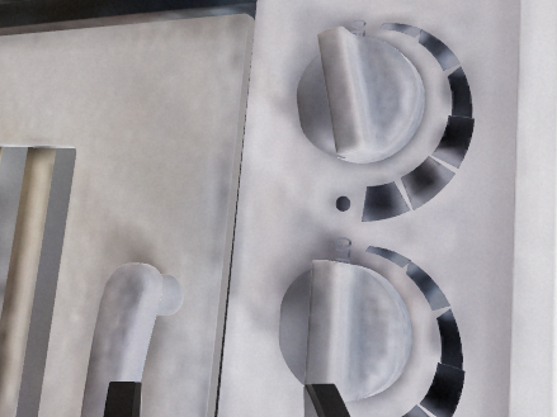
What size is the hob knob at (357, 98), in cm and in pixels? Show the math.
Real size ~ 3.9 cm
Endpoints: (300, 78), (421, 120)
Apparent size = sqrt((421 - 300)**2 + (120 - 78)**2) = 128 px
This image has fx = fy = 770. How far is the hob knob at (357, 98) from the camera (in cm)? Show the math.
Distance from the camera = focal length * real size / apparent size = 770 * 3.9 / 128 = 23.5 cm
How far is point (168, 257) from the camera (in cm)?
27.9
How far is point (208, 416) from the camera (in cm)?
25.7
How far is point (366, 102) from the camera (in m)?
0.230
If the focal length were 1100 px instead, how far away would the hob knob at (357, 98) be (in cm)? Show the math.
Distance from the camera = focal length * real size / apparent size = 1100 * 3.9 / 128 = 33.5 cm
